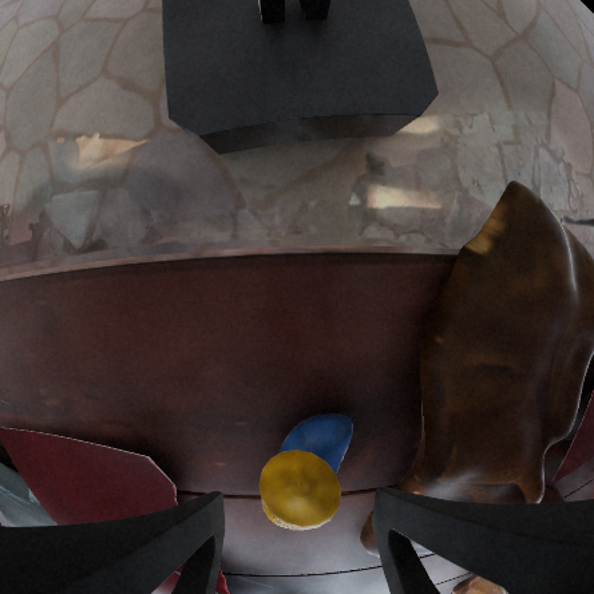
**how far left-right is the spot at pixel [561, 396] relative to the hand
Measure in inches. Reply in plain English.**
I need to move sideways to line up with the spot at pixel [561, 396], and the move is 5 inches right.

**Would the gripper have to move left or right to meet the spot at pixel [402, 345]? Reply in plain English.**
To line up with the spot at pixel [402, 345], the gripper must shift right.

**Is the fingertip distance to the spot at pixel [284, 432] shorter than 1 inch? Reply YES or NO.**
NO

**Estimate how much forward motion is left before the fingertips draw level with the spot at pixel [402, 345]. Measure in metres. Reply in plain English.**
For the fingertips to be even with the spot at pixel [402, 345], the arm must advance 0.02 metres.

